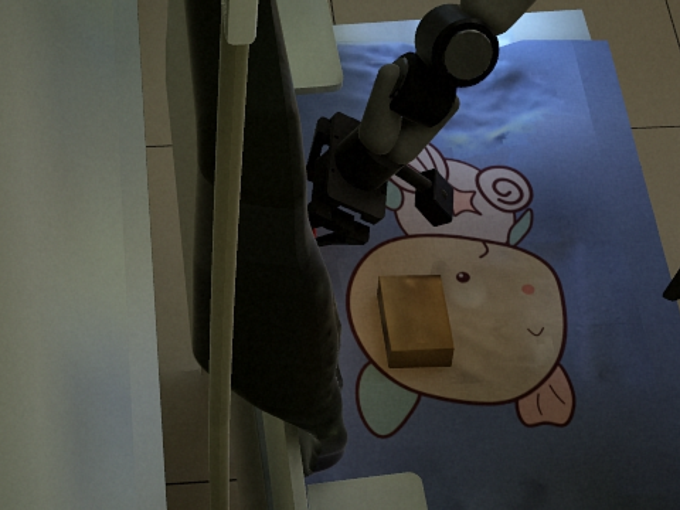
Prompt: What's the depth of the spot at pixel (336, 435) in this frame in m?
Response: 1.34 metres or so.

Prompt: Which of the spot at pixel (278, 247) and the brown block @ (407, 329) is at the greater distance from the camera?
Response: Farther: the brown block @ (407, 329)

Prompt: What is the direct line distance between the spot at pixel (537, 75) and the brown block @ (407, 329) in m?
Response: Best guess: 0.39 metres.

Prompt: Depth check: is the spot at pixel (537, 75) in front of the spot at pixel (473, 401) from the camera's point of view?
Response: No.

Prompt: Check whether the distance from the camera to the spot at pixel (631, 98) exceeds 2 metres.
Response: Yes.

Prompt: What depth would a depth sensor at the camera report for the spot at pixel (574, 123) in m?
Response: About 1.77 metres.

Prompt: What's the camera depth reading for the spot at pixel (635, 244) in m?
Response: It's 1.69 metres away.

